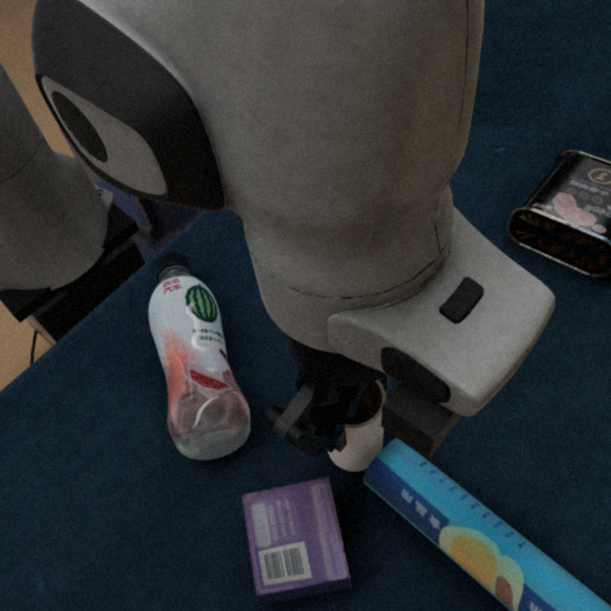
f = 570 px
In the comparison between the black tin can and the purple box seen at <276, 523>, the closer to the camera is the purple box.
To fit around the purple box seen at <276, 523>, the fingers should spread 2.6 inches.
